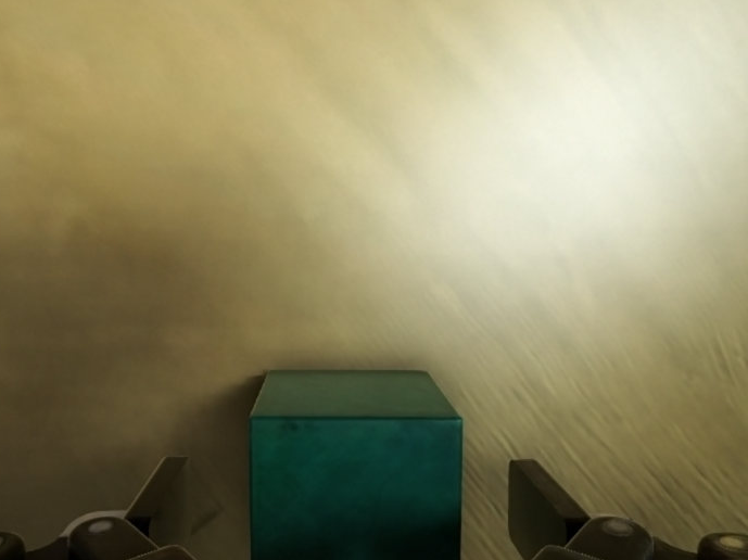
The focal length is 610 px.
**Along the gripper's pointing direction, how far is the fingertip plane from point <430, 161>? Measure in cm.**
Around 2.0 cm to go.

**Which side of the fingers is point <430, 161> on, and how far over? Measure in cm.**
For point <430, 161>: 2.5 cm to the right.

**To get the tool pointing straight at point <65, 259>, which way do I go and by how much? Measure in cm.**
Jog 8.8 cm to the left and 6.0 cm up.

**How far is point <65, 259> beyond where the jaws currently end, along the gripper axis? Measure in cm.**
Looks like 2.0 cm.

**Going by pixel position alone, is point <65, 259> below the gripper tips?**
No.

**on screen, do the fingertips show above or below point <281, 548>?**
The fingertips appear above point <281, 548> in the photo.

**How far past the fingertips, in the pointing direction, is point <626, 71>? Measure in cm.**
Something like 1.9 cm.

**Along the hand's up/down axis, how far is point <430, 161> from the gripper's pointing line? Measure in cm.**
Shift 9.1 cm up to line up.

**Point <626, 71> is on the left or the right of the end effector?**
Right.

